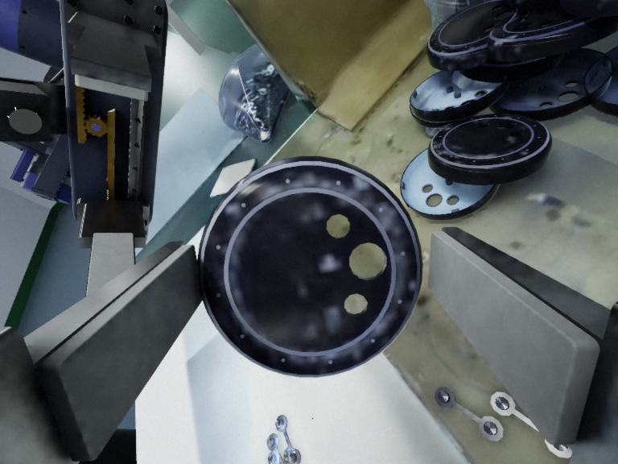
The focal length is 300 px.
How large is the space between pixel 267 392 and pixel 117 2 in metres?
0.250

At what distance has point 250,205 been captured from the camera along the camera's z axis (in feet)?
0.266

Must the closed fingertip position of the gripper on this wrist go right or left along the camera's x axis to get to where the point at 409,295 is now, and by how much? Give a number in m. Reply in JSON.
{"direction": "right", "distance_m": 0.027}

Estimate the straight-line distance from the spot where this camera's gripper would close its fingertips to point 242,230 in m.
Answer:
0.022

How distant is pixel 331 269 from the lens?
8.3 cm

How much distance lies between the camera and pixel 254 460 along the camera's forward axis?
8.29 inches

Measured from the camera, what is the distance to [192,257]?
8.4 cm

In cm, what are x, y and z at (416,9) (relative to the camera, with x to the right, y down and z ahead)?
(12.4, -25.8, 35.0)

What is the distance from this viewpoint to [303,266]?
83 mm

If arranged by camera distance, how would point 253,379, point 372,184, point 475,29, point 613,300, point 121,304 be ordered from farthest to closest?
point 253,379 > point 475,29 > point 613,300 > point 372,184 > point 121,304

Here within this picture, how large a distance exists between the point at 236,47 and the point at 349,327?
3.032ft

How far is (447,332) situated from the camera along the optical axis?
0.570 ft

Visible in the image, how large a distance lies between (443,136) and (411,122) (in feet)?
0.284

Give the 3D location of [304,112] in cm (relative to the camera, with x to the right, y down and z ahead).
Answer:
(-0.6, -16.3, 41.4)

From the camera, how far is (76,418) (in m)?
0.042

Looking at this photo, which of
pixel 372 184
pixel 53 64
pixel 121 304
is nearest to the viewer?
pixel 121 304

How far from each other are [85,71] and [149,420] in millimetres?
322

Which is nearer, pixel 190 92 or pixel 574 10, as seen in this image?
pixel 574 10

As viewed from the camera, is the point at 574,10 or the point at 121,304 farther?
the point at 574,10

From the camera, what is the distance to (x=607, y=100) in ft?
0.587

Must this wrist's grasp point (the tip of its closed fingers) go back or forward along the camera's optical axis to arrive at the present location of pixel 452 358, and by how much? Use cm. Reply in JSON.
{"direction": "forward", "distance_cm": 7.9}

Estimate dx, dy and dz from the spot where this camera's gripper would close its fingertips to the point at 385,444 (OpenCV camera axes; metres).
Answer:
(0.042, 0.110, 0.084)

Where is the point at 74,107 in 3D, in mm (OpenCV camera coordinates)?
(-125, -66, 161)

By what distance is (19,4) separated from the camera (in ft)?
0.857

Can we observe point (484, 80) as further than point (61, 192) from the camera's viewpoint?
No

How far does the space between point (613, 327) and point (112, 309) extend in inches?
2.85

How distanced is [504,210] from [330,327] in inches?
6.32
